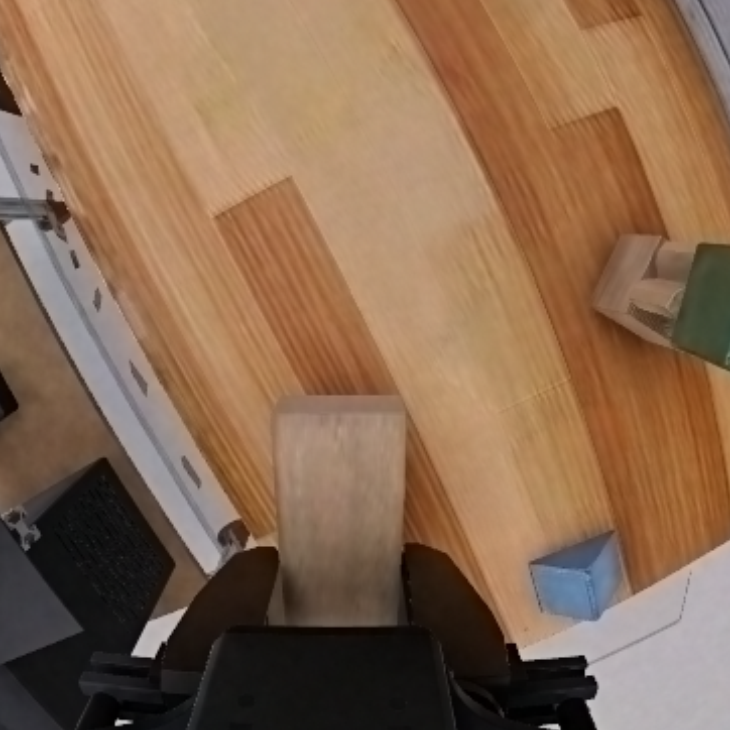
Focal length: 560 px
Q: Please report the distance between the lens and the blue block seen at column 567, row 573. (in inches) No need to be exact.
A: 8 inches
Q: Please report the distance between the lens and the plain wood cube seen at column 642, row 267. (in inches) No need to be exact.
A: 6 inches
Q: Please report the distance between the lens and pixel column 398, row 301. (in inches) No need to be exact.
A: 8 inches
Q: Please report the distance between the lens and pixel column 164, row 299. (in inches) No need to be exact.
A: 8 inches
Q: Please report the distance between the lens and pixel column 509, row 422. (in inches) No need to be exact.
A: 8 inches
Q: Please report the distance between the lens and pixel column 472, row 240. (in inches) No need to be exact.
A: 7 inches
Q: How far does the camera sit from pixel column 341, row 355? (in inches) No need to be exact.
A: 8 inches
Q: how far is the plain wood cube seen at column 642, row 267 from pixel column 472, row 240 in real life
(in inches) No need to be exact.
A: 2 inches
